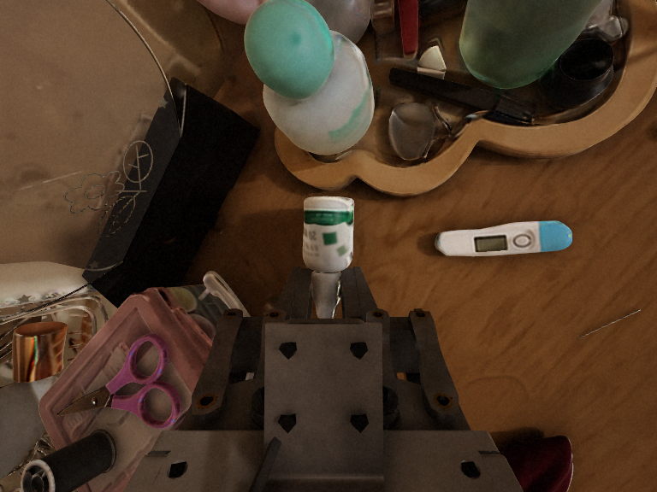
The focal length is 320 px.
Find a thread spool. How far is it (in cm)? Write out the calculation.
Pixel: (90, 453)
Endpoints: (59, 449), (78, 487)
Size in pixels = sqrt((78 - 59)^2 + (487 - 449)^2) = 42 px
Real size: about 2.2 cm
Distance = focal length * real size / size in pixels = 320 * 2.2 / 42 = 16.8 cm
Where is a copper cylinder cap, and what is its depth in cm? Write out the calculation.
Pixel: (43, 351)
Endpoints: (39, 322), (39, 380)
Size in pixels = 380 - 322 = 58 px
Real size: about 4.6 cm
Distance = focal length * real size / size in pixels = 320 * 4.6 / 58 = 25.4 cm
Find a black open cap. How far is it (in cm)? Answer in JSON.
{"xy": [592, 72], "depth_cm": 18.5}
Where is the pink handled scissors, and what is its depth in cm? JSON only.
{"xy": [137, 405], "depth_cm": 18.1}
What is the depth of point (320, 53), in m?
0.123
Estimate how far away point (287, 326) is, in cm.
7.4
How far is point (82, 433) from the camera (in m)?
0.201
